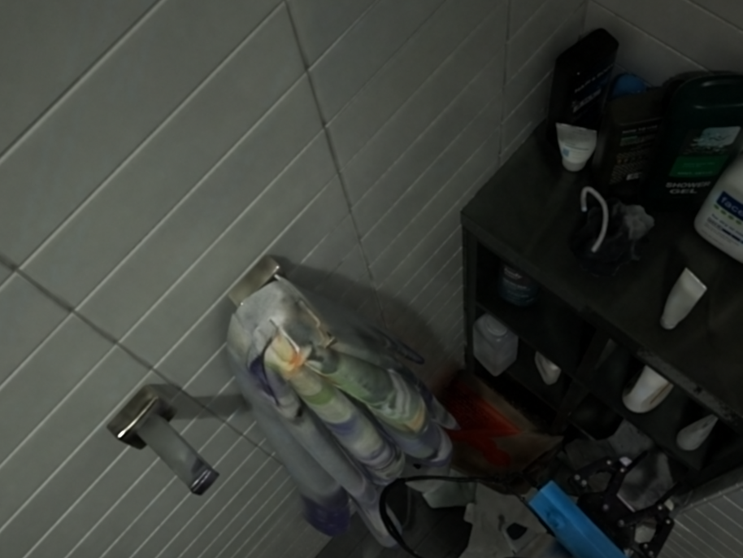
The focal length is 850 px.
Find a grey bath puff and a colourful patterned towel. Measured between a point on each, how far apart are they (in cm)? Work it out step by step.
Grey bath puff: pixel (626, 239), depth ≈ 93.3 cm
Colourful patterned towel: pixel (296, 374), depth ≈ 70.7 cm
Offset across the image ≈ 38.0 cm
Depth offset = 93.3 − 70.7 = 22.6 cm
Straight-line distance = √(offset across the image² + depth offset²) = √(38.0² + 22.6²) = 44.2 cm
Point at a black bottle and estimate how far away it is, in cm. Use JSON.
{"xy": [582, 62], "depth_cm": 90.1}
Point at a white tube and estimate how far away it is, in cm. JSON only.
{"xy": [693, 291], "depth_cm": 85.8}
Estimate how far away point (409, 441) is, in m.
1.011
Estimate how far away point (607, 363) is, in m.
1.253
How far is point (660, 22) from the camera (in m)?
0.856
